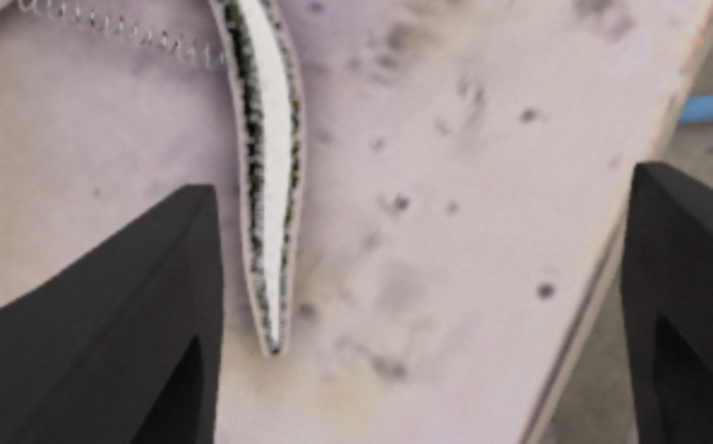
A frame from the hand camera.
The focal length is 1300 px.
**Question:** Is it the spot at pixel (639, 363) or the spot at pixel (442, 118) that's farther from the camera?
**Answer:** The spot at pixel (442, 118)

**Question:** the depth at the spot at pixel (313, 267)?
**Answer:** 322 mm

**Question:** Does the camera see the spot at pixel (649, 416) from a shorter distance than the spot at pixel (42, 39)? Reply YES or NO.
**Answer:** YES

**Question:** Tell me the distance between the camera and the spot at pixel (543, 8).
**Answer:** 328 mm

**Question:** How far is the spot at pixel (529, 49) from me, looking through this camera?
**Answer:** 327 mm

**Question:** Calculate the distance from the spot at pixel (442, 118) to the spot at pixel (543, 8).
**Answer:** 39 mm

